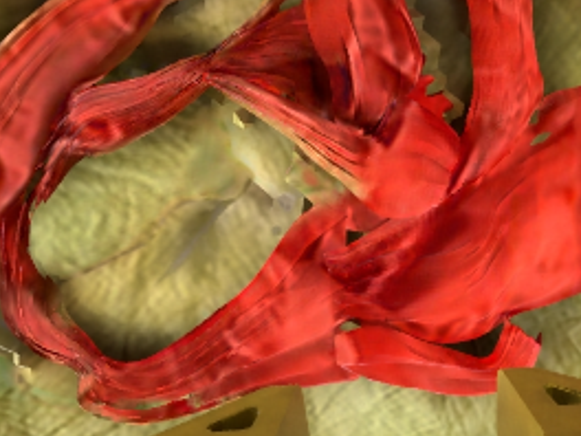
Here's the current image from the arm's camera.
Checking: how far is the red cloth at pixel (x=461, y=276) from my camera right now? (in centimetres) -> 17.6 cm
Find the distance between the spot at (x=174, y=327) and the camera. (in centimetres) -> 19.7 cm
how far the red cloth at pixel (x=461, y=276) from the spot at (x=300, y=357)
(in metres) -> 0.054 m
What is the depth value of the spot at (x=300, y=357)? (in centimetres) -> 19.4 cm
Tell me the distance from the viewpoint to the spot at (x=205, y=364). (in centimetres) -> 18.9 cm
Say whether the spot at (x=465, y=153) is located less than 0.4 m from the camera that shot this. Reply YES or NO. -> YES
